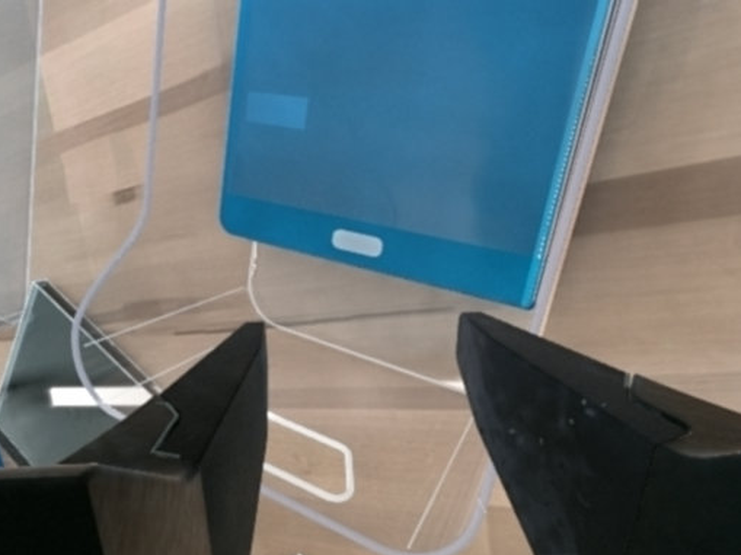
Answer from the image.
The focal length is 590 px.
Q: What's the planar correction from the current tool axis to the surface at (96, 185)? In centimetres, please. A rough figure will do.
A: 13 left and 3 down
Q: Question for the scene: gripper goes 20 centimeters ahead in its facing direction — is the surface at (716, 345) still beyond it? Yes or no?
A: no
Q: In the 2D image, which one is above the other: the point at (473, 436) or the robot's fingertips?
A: the robot's fingertips
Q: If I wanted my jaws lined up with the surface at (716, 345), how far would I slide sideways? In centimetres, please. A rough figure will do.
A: 14 right
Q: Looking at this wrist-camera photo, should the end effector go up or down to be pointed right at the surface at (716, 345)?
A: down
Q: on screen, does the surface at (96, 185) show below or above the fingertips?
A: above
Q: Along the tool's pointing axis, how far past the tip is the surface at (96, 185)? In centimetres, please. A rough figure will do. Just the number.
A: 25
